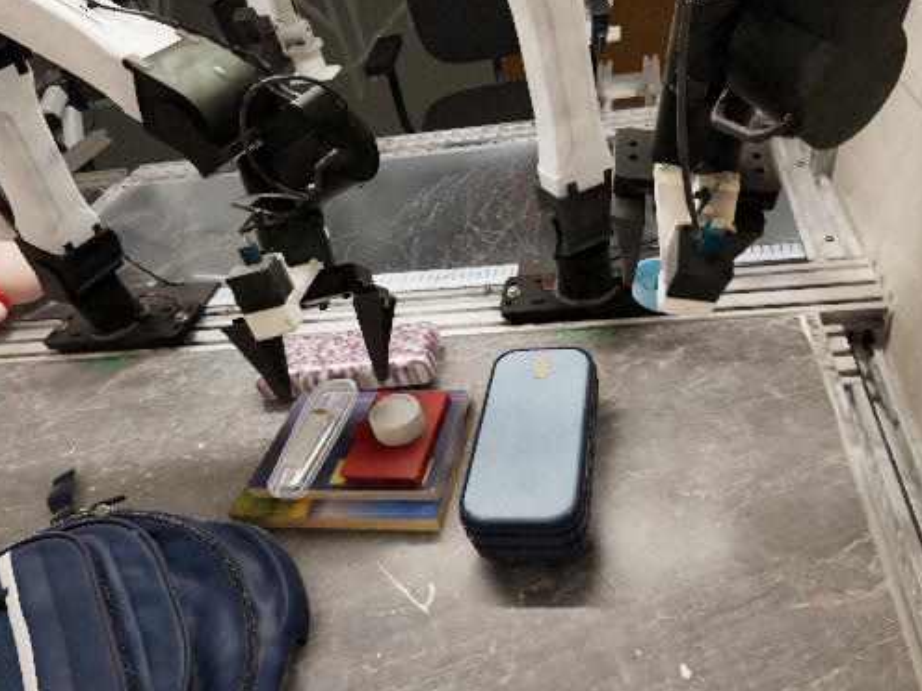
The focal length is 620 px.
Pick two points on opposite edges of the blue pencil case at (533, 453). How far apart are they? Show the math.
True size: about 10.5 cm
Edge pixels: (472, 449), (594, 458)
Size in the image = sqrt((594 - 472)^2 + (458 - 449)^2) = 122 px
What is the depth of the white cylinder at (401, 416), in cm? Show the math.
True size: about 4.4 cm
Edge pixels: (373, 431), (419, 408)
Size in the image = sqrt((419 - 373)^2 + (431 - 408)^2) = 51 px
Depth = focal length * true size / size in the image = 620 * 4.4 / 51 = 53.5 cm
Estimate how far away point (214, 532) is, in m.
0.53
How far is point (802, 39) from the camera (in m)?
0.28
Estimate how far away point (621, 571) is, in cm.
49.0
